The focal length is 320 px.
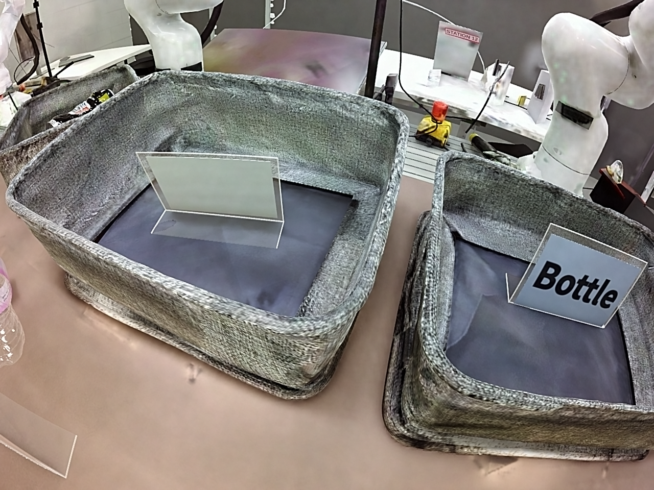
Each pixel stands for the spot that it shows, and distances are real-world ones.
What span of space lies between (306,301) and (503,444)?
17.4 cm

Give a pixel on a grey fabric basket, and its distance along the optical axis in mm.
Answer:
[255,304], 227 mm

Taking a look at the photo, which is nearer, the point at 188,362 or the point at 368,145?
the point at 188,362

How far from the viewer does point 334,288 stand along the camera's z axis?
0.234 meters

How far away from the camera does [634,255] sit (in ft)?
0.805

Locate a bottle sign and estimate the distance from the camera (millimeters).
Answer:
[571,279], 212 millimeters

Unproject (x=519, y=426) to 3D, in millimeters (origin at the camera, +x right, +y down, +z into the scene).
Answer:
(105, 100, 132)

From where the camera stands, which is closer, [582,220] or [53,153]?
[53,153]

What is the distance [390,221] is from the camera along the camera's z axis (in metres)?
0.162

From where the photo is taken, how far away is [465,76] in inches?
43.46

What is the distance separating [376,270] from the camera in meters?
0.140

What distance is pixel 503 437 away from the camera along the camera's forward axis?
152 millimetres

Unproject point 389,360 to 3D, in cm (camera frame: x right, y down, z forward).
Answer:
(4.2, 7.8, 20.4)

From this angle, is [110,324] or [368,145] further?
[368,145]

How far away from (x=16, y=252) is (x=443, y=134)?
0.831m

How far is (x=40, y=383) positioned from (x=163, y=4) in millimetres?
656

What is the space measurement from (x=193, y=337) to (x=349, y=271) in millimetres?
125

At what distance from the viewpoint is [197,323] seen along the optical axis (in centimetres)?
15.3

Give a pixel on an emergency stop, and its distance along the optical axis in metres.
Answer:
[437, 139], 0.721 metres

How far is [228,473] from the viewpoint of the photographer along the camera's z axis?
5.79 inches

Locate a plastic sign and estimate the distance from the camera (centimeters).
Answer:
(186, 190), 25.8 centimeters
